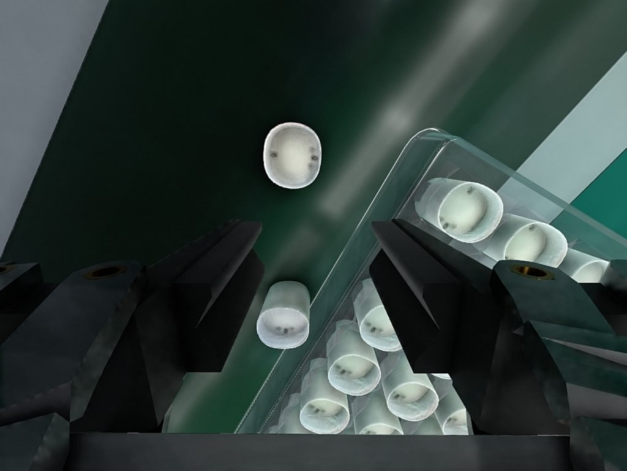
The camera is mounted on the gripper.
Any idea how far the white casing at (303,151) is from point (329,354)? A straight line from the white casing at (303,151) to point (329,354) would be 5 inches long.
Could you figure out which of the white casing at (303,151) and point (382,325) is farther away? Checking the white casing at (303,151) against point (382,325), the farther from the camera turns out to be point (382,325).
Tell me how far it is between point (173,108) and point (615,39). Taking depth into account, point (173,108) and point (615,39) are 9 inches apart.
